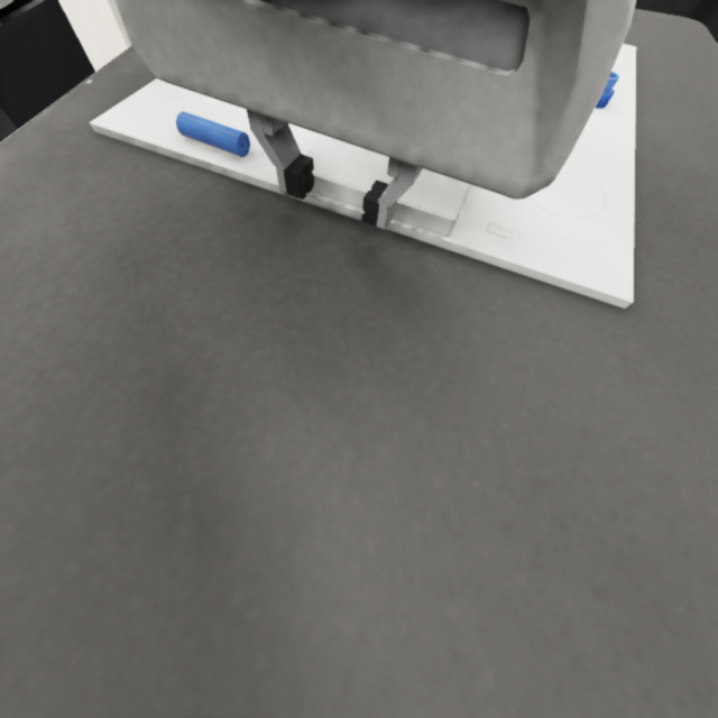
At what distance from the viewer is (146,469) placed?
140mm

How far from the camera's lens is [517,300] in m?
0.20

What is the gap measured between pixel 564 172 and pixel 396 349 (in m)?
0.20

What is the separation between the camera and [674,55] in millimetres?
374

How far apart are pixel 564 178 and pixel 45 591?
36.2 cm

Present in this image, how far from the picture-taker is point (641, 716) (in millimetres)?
113

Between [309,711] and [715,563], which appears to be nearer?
[309,711]

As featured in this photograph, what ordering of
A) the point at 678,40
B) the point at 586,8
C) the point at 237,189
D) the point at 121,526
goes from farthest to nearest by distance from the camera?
1. the point at 678,40
2. the point at 237,189
3. the point at 121,526
4. the point at 586,8

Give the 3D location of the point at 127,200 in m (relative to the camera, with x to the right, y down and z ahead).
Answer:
(-0.150, -0.103, 0.215)

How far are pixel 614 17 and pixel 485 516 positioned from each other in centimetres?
16.4

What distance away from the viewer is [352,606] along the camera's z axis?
12.3 centimetres

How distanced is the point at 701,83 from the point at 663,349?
14.69 inches

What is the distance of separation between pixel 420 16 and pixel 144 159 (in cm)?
21.6

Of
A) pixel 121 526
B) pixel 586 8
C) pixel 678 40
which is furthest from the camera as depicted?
pixel 678 40

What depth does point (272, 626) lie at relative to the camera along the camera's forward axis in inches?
4.67

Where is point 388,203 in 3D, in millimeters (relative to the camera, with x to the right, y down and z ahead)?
(16, -82, 174)

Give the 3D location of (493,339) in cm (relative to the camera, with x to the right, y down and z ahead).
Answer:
(7.3, -1.1, 18.1)

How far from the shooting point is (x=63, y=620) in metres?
0.12

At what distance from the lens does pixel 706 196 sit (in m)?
0.25

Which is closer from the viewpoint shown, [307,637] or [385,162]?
[307,637]

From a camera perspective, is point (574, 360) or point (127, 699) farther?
point (574, 360)

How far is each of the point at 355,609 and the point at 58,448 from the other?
0.458 ft

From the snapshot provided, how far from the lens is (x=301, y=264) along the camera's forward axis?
198 millimetres
